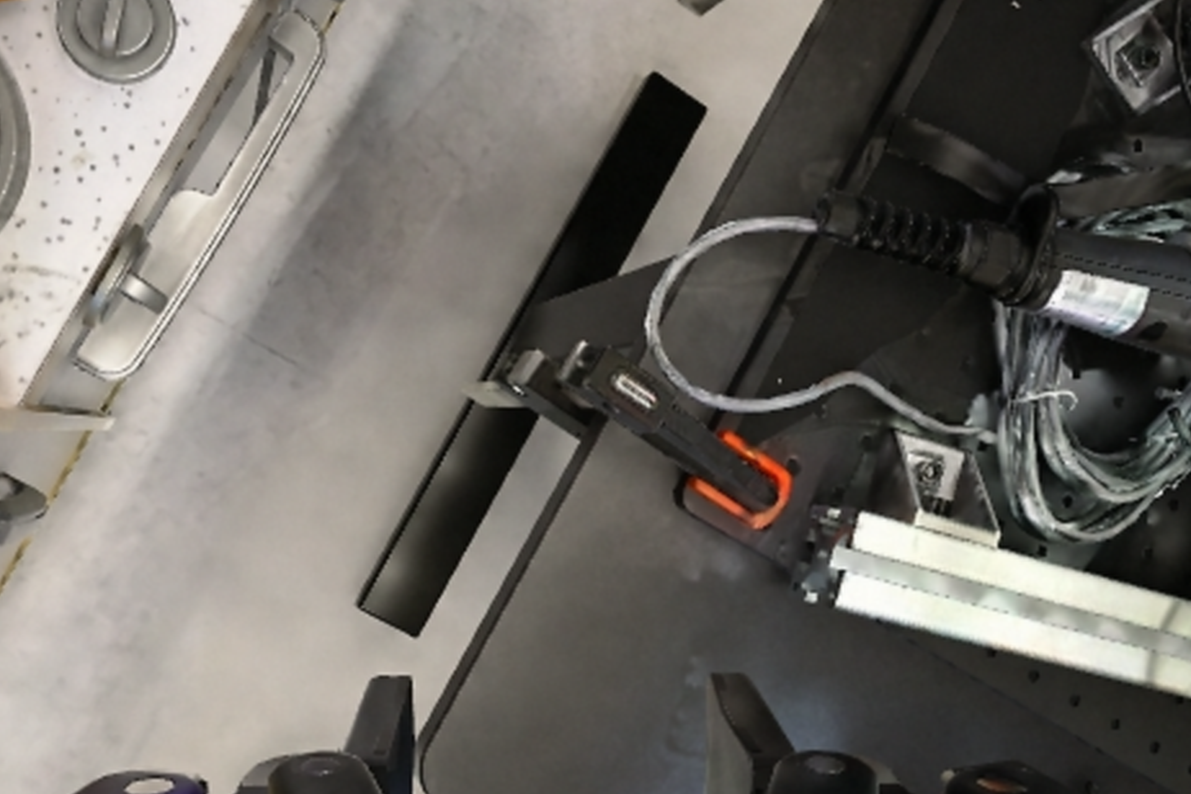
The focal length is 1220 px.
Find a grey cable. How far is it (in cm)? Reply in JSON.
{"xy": [1143, 452], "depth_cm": 53.7}
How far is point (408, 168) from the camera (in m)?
1.172
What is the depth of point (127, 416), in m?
1.128
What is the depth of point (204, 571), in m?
1.157
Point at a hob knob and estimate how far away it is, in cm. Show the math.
Position in the image: (122, 19)
Edges: (75, 19), (154, 19)
Span in pixels = 154 - 75 = 79 px
Real span: about 3.5 cm
Depth = focal length * real span / span in pixels = 1220 * 3.5 / 79 = 54.1 cm
